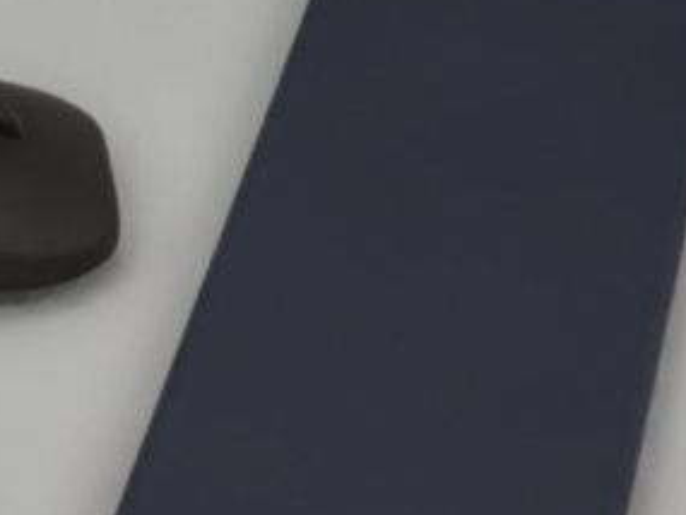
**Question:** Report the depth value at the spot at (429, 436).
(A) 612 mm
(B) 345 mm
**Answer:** (A) 612 mm

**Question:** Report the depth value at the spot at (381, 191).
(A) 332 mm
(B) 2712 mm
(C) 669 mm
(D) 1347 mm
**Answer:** (C) 669 mm

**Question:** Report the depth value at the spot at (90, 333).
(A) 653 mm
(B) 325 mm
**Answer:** (A) 653 mm

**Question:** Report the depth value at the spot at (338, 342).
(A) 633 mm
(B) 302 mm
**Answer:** (A) 633 mm

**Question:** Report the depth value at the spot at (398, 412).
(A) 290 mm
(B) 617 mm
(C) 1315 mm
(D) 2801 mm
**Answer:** (B) 617 mm

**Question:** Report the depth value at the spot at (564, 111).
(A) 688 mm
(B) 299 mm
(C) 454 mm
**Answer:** (A) 688 mm

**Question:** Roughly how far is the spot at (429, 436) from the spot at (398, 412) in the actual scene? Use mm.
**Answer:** 9 mm

